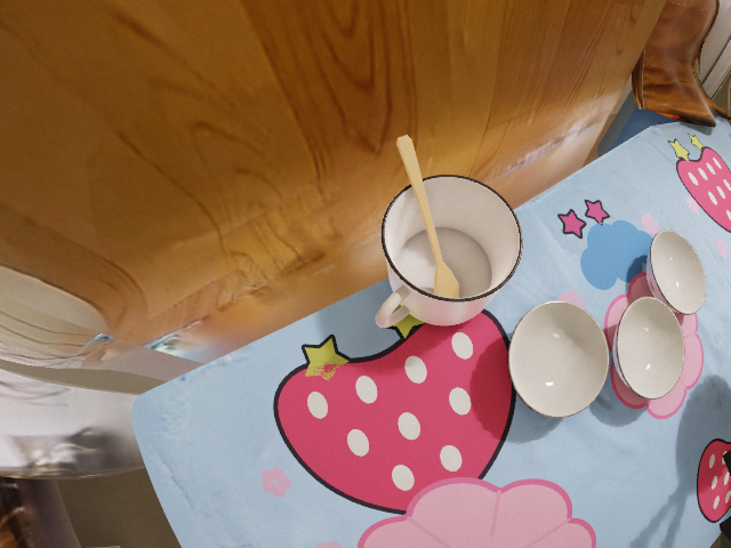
Distance between the tan spoon at x=451, y=288 and the white bowl at x=573, y=367 please
I need it in cm. Reply in plain English.
From the tan spoon at x=451, y=288 to the white bowl at x=573, y=367 it is 12.8 centimeters.

Distance between the surface at x=442, y=225 and the surface at x=677, y=251 please
I need it in cm. Reply in plain English.
From the surface at x=442, y=225 to the surface at x=677, y=251 it is 27.3 centimeters.

Distance between the surface at x=649, y=329 and the surface at x=409, y=217 please
I need it in cm. Reply in plain English.
From the surface at x=649, y=329 to the surface at x=409, y=217 it is 25.6 centimeters.

Distance between the surface at x=642, y=101 and the surface at x=659, y=86 please
I need it in cm. Reply in plain English.
From the surface at x=642, y=101 to the surface at x=659, y=86 it is 6.8 centimeters.

Is distance camera to the white bowl at x=573, y=367 smaller than 9.5 centimeters?
no

Of the surface at x=642, y=101 and the tan spoon at x=451, y=288, which is a longer way from the camera? Reply in plain English.
Of the surface at x=642, y=101 and the tan spoon at x=451, y=288, the camera is farther from the surface at x=642, y=101.

